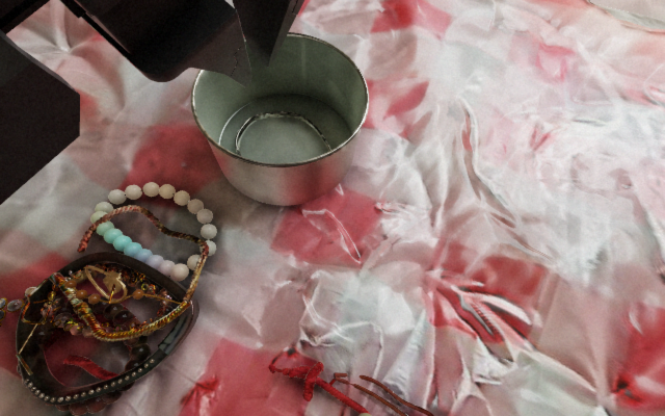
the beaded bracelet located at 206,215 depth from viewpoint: 18.6 cm
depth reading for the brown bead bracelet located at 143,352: 15.6 cm
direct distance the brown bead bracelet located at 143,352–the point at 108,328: 2.2 cm
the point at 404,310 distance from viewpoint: 18.4 cm
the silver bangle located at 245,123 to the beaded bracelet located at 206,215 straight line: 7.5 cm
